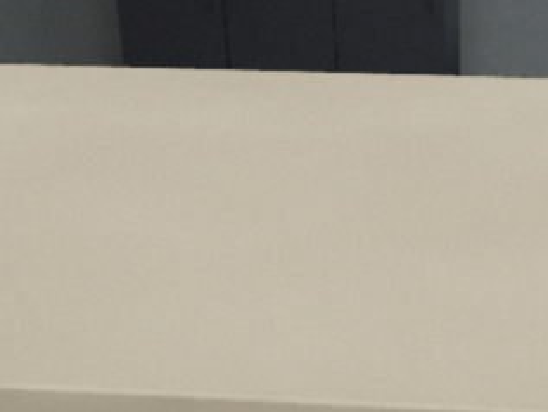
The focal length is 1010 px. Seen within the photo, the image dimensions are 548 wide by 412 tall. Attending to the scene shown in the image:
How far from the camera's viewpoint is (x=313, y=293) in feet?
0.328

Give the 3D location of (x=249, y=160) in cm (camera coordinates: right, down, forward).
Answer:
(-0.3, -0.6, 14.2)

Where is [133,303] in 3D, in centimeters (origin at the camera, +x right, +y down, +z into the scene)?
(-1.3, 0.9, 10.1)

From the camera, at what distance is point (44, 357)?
0.304 ft

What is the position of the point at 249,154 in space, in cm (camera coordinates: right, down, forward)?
(-0.3, -0.7, 14.4)

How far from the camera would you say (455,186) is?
12.6 centimetres

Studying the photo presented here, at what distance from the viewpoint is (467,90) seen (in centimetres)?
17.2

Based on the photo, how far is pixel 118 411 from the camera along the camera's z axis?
0.087m

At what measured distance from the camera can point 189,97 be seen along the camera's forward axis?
0.176 m

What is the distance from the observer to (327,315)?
0.095 metres

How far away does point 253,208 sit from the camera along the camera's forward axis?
0.405 ft

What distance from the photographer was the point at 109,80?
0.625ft

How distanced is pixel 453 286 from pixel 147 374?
0.099 ft
